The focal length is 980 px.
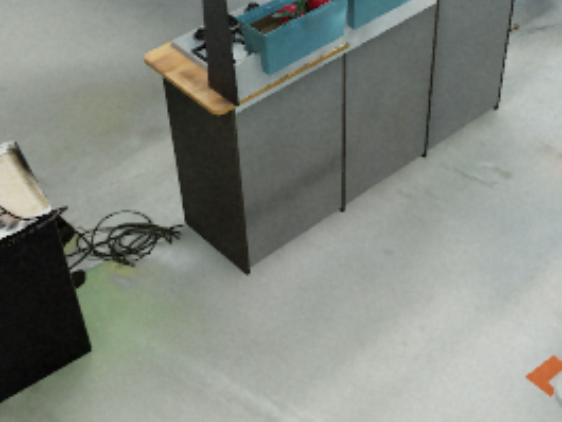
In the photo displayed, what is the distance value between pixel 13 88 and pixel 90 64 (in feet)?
0.83

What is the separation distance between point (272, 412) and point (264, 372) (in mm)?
119

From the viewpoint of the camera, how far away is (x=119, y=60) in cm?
332.9

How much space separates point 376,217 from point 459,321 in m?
0.43

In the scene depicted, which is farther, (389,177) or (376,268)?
(389,177)

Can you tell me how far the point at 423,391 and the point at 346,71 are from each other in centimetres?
80.7

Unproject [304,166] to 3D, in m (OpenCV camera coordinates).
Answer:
(0.060, -0.114, 2.538)

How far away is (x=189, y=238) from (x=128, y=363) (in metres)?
0.43

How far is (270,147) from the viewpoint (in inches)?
94.57

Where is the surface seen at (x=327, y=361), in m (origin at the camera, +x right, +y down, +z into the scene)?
(0.114, 0.369, 2.408)

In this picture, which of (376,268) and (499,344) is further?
(376,268)

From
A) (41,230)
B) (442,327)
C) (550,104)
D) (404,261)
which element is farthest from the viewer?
(550,104)

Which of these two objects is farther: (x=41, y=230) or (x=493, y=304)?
(x=493, y=304)

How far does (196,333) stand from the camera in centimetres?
248.8

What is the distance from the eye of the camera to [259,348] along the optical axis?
2.45m

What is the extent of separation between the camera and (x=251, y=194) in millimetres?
2449

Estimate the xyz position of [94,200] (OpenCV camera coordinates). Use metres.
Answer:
(-0.525, -0.030, 2.850)

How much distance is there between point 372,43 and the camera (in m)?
2.46

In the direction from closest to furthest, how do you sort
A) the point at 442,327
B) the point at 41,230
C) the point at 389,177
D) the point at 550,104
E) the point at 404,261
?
the point at 41,230, the point at 442,327, the point at 404,261, the point at 389,177, the point at 550,104

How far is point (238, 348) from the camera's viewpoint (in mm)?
2449

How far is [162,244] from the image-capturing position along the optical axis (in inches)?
106.86

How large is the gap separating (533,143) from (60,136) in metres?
1.44

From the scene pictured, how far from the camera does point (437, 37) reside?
8.663 feet
